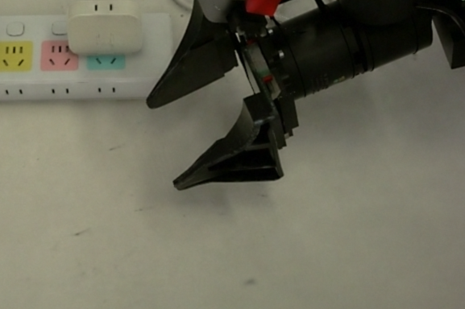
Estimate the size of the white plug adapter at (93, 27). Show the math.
Actual size ≈ 6.4 cm
Edge pixels: (66, 27), (141, 27)
Apparent size = 141 - 66 = 75 px
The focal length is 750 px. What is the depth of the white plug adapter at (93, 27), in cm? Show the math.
Distance from the camera = focal length * actual size / apparent size = 750 * 6.4 / 75 = 64.0 cm
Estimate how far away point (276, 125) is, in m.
0.490
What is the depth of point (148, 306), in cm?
59.8
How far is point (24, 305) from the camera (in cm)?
60.0
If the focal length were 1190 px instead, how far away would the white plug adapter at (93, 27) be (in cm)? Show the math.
Distance from the camera = focal length * actual size / apparent size = 1190 * 6.4 / 75 = 101.5 cm
